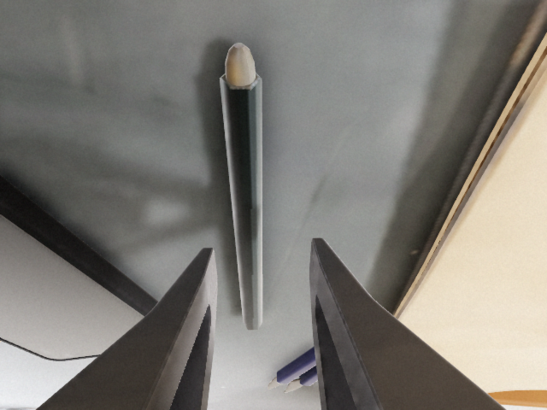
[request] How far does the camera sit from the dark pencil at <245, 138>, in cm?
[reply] 10.0 cm.
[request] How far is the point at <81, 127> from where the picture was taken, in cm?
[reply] 10.8 cm.
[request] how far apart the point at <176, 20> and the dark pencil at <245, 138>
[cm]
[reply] 2.9 cm.
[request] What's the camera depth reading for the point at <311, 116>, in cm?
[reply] 10.6 cm.
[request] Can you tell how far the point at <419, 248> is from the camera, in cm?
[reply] 15.6 cm.
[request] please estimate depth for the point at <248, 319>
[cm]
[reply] 18.5 cm.
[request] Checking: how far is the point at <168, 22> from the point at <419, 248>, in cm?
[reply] 11.5 cm.
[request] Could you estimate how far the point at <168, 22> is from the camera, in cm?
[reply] 8.6 cm.
